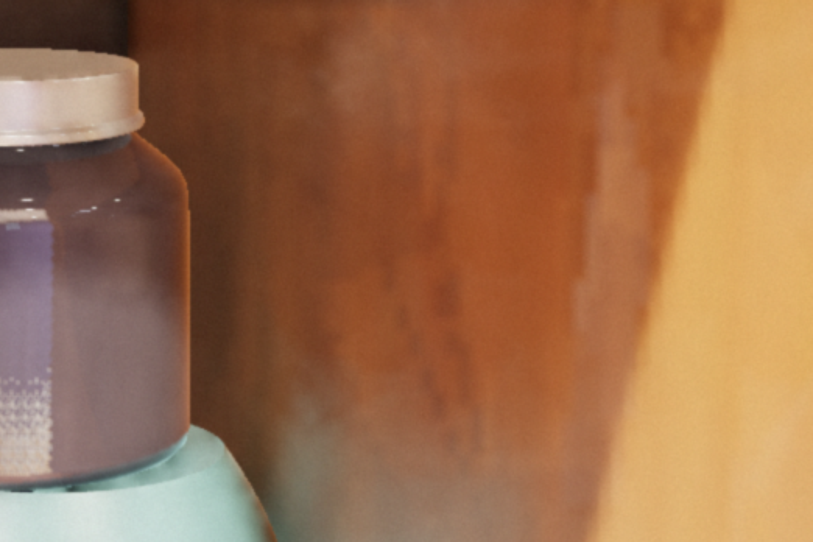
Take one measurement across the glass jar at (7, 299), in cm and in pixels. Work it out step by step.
True span ≈ 9.5 cm
Endpoints: (7, 48), (7, 490)
Apparent span = 490 − 48 = 442 px
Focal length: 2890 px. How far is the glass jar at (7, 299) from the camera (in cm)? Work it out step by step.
Distance from the camera = focal length × true span / apparent span = 2890 × 9.5 / 442 = 62.1 cm
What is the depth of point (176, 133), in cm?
70.1
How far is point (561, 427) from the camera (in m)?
0.486
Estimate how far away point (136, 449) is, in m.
0.595
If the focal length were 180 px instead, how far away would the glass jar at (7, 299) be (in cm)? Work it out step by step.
Distance from the camera = focal length × true span / apparent span = 180 × 9.5 / 442 = 3.9 cm
